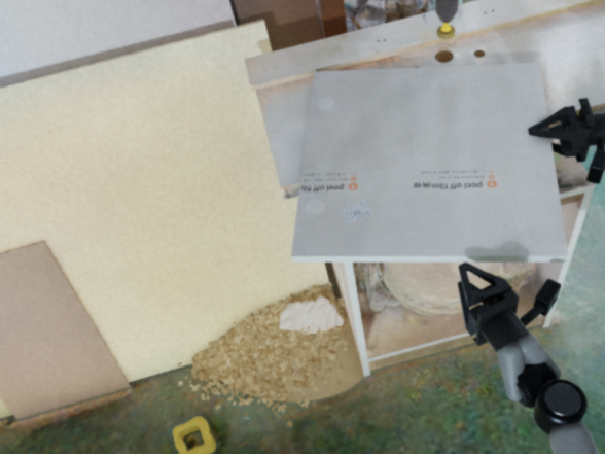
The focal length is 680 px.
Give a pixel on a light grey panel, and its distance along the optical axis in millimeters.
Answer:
[417,182], 1172 millimeters

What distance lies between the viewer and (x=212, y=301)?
6.167 ft

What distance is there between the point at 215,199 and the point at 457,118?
0.70m

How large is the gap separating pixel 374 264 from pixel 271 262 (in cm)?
28.1

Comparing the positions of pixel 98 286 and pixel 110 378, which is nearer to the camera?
pixel 98 286

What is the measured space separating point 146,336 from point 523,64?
1.22 m

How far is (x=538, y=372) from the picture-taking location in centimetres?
94.8

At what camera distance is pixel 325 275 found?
189.9 centimetres

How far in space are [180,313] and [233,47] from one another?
0.76 metres

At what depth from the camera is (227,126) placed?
161.2 centimetres

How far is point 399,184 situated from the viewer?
3.854ft

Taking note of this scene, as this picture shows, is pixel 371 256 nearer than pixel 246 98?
Yes

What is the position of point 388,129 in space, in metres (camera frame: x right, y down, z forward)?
(0.160, -0.181, 1.255)

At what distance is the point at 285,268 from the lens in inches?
73.33

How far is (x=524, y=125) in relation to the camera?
1.21 m

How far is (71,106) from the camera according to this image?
152.5cm

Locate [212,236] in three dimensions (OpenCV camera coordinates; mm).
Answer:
(-233, 24, 1768)
